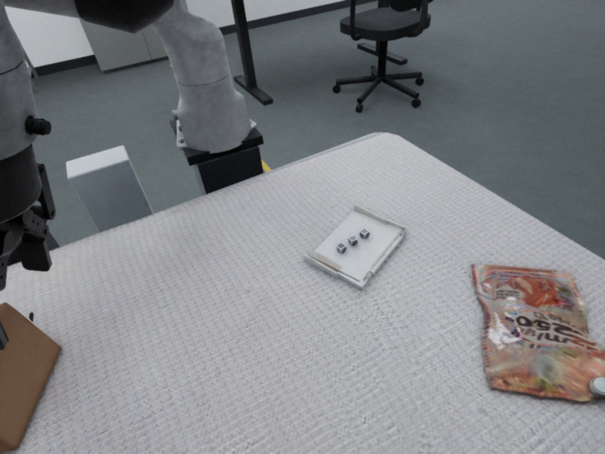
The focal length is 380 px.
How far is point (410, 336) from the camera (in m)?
0.458
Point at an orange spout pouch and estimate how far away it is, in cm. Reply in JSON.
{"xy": [538, 339], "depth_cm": 42.6}
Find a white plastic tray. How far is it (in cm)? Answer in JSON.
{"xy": [368, 261], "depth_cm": 54.6}
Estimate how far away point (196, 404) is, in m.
0.417
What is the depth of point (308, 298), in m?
0.514
